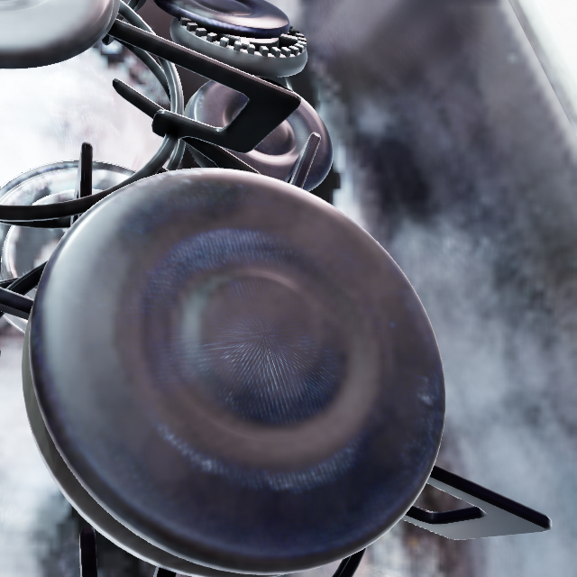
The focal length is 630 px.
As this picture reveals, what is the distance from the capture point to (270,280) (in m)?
0.156

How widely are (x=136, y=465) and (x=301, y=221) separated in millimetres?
78

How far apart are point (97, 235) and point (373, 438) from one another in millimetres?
77

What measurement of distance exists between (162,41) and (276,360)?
0.131 metres

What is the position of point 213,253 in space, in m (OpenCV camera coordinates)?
(-0.018, -0.008, 0.153)

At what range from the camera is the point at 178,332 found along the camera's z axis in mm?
139

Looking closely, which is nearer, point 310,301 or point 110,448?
point 110,448

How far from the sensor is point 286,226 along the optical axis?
165mm

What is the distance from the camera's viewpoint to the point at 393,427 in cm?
14.7

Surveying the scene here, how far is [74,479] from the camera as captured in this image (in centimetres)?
12.4

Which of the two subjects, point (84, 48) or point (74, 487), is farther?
point (84, 48)

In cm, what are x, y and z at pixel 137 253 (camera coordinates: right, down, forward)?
(-3.4, -0.8, 14.3)

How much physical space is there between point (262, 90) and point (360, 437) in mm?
138

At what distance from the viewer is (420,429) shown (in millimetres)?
149

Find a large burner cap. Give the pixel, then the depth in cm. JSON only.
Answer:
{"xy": [184, 315], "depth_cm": 14.2}

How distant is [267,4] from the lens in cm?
36.5

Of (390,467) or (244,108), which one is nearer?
(390,467)

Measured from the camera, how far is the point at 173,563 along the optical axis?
0.126m
